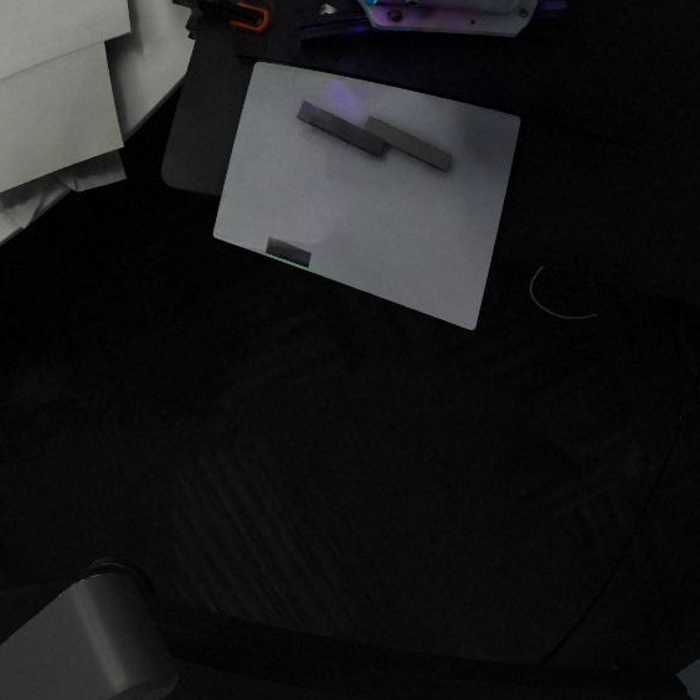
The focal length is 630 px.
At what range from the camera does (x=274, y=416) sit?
154.1 cm

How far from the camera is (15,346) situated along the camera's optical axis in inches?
59.34

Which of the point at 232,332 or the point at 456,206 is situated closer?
the point at 456,206

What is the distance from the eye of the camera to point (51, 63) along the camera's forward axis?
695 millimetres

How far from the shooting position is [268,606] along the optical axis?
1610 millimetres

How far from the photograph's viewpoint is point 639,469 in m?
1.581

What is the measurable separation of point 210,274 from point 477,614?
3.810 ft

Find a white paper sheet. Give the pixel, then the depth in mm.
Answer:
[91,0], 689 mm

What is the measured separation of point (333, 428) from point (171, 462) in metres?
0.427

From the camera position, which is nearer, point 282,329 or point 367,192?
point 367,192

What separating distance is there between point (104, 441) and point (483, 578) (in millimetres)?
1073

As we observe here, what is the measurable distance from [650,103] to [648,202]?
119 mm

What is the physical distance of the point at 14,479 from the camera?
1.554 meters

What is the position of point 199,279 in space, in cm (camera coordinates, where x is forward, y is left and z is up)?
(149.5, 36.9, 16.9)

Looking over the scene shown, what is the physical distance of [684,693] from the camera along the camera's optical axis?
0.298 meters

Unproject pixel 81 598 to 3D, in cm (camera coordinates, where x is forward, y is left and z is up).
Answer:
(18.3, 8.9, -8.2)

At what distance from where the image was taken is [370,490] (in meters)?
1.571

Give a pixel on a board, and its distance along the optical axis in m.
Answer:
[314, 166], 0.619 m
